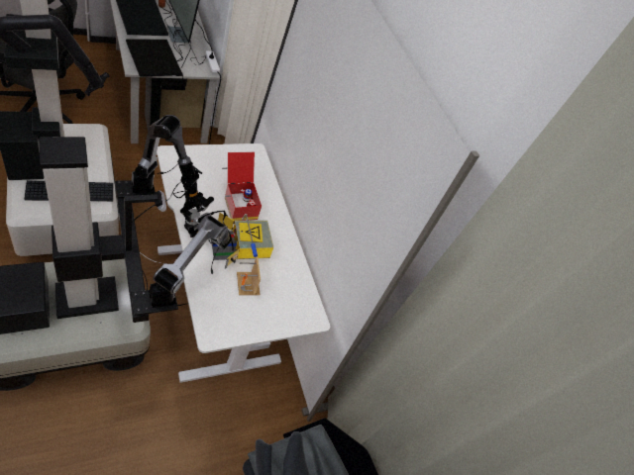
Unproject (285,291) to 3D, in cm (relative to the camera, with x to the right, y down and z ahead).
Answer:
(-14.5, 25.1, 235.5)

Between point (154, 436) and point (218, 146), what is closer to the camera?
point (154, 436)

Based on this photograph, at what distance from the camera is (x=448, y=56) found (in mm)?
1799

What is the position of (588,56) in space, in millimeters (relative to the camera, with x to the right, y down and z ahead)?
(699, -465, 1304)

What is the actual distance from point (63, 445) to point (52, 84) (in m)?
1.716

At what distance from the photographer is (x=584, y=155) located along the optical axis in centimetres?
120.8

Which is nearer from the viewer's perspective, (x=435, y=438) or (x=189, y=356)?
(x=435, y=438)

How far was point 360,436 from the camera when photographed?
8.010 feet

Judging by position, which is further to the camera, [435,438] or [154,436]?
[154,436]

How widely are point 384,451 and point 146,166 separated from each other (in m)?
1.648

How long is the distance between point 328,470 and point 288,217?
3.983 feet

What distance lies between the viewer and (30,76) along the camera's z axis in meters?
3.142

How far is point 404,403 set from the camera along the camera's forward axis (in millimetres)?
2029

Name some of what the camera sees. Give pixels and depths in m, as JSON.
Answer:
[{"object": "wooden stand", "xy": [255, 274], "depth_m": 2.271}, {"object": "black rectangular slab", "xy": [150, 61], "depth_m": 3.246}, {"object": "screen", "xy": [183, 12], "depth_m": 3.329}]

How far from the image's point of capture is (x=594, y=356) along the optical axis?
1.221 meters

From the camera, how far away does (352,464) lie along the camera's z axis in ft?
7.385

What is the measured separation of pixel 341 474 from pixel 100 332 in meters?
1.247

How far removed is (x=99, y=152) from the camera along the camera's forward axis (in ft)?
9.752
